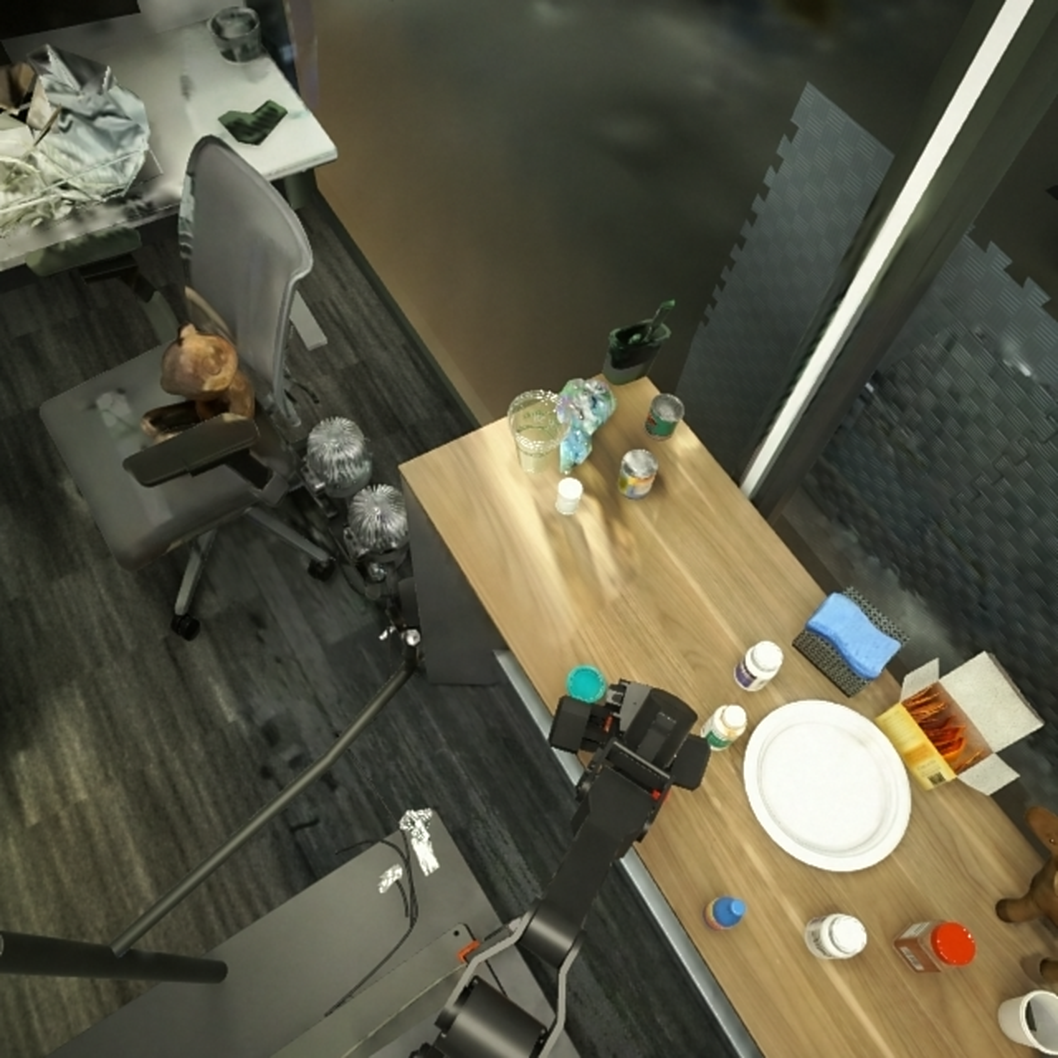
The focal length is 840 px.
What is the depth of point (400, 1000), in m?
1.090
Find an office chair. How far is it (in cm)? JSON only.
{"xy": [247, 238], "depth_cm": 175.0}
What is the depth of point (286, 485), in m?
1.977
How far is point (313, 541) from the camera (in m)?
2.429
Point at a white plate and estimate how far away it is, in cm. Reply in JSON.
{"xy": [799, 784], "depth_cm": 111.5}
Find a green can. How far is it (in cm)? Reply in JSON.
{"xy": [660, 407], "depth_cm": 132.9}
